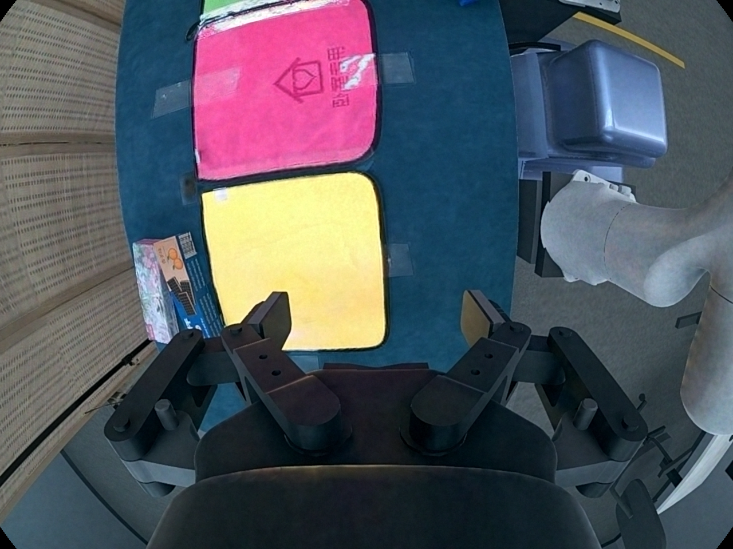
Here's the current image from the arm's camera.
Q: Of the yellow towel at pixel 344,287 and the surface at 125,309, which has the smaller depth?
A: The yellow towel at pixel 344,287
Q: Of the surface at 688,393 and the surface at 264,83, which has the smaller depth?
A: The surface at 688,393
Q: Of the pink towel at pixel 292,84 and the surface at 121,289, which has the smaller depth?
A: The pink towel at pixel 292,84
